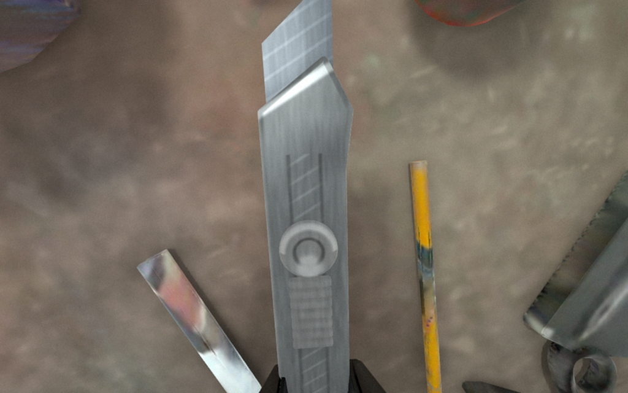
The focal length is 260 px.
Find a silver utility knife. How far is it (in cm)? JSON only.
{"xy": [309, 86], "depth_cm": 5.9}
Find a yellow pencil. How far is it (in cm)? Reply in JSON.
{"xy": [427, 287], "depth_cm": 13.2}
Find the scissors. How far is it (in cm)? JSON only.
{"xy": [560, 374], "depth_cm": 14.2}
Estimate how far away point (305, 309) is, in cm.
6.9
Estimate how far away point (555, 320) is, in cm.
13.5
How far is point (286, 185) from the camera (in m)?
0.063
